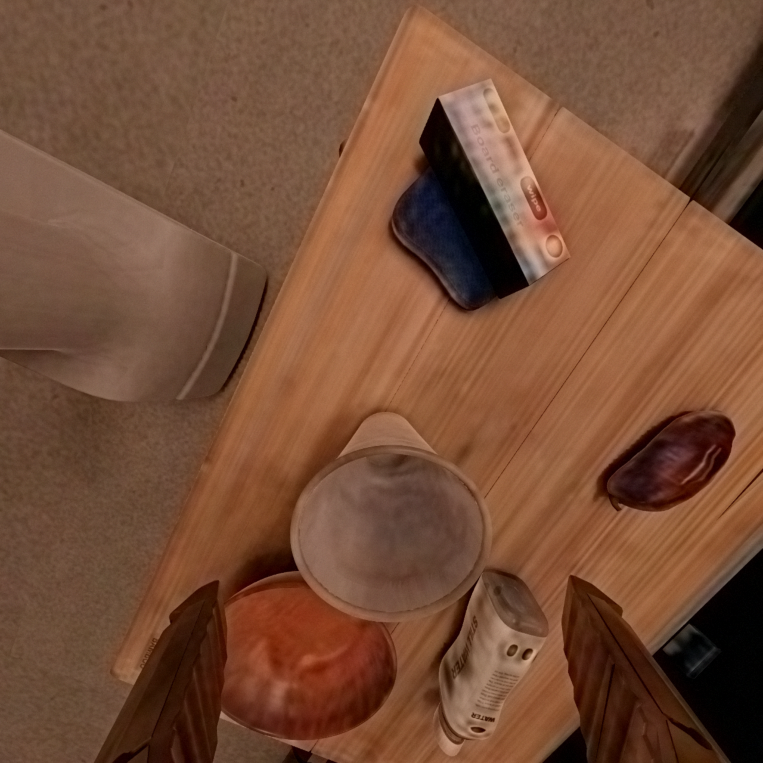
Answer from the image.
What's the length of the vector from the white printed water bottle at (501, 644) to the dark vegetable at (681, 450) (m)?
0.253 m
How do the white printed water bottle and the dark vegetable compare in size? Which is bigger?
The white printed water bottle
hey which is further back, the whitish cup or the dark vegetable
The dark vegetable
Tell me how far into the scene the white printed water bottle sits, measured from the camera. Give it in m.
0.224 m
